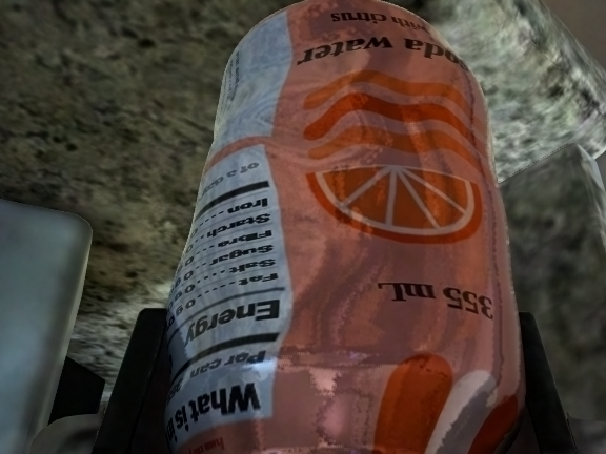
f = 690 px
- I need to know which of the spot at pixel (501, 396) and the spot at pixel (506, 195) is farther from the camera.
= spot at pixel (506, 195)
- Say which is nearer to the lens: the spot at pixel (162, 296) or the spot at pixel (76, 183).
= spot at pixel (76, 183)
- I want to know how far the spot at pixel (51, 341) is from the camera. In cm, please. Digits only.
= 25.2
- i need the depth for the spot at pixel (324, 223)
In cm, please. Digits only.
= 12.7
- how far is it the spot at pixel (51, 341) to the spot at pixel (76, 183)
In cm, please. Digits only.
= 6.1
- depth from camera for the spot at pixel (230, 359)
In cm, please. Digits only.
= 11.0
